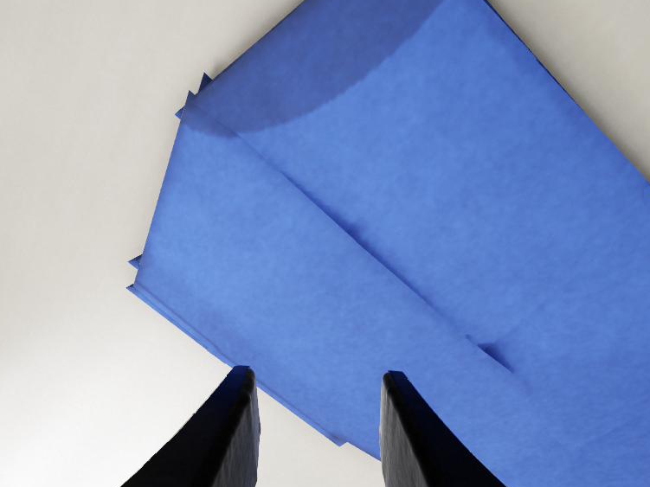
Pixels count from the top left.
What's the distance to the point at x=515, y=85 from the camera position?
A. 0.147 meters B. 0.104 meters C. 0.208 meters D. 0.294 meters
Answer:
B
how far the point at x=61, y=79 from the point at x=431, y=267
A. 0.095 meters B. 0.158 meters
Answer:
B
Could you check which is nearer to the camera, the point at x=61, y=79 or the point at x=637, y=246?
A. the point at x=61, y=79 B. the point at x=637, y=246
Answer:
B
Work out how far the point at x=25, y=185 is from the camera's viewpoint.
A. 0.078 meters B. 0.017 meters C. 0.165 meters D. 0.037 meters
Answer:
C
